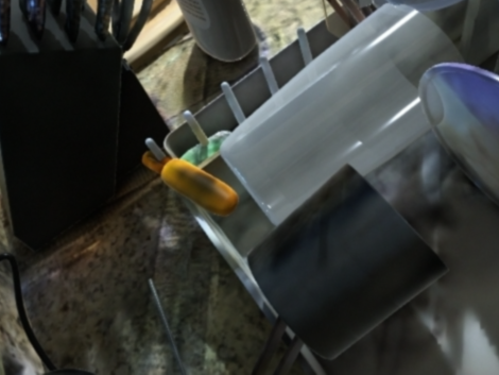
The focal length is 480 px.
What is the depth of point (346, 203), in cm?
27.1
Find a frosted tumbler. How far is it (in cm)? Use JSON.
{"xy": [351, 103], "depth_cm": 32.3}
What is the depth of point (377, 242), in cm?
25.8
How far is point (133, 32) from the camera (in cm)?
44.2
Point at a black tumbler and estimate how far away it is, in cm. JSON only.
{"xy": [307, 282], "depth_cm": 26.7}
